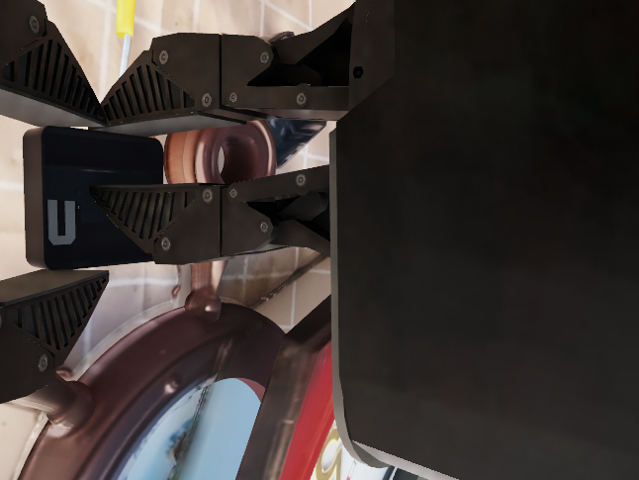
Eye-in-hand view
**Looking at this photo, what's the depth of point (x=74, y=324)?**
168 millimetres.

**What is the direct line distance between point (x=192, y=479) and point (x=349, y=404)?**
266 millimetres.

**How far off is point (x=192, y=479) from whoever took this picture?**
262 millimetres.

